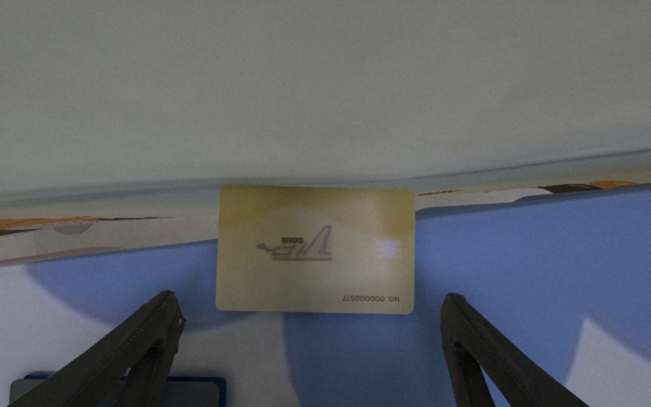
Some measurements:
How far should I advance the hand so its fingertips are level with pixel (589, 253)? 30 millimeters forward.
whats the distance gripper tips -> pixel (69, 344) It measures 112 millimeters.
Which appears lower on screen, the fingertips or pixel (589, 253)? In the frame, the fingertips appear lower than pixel (589, 253).
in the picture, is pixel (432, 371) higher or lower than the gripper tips Pixel (432, 371) is lower in the picture.
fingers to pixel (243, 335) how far About 47 millimeters from pixel (243, 335).
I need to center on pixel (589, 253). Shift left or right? Right, I think.
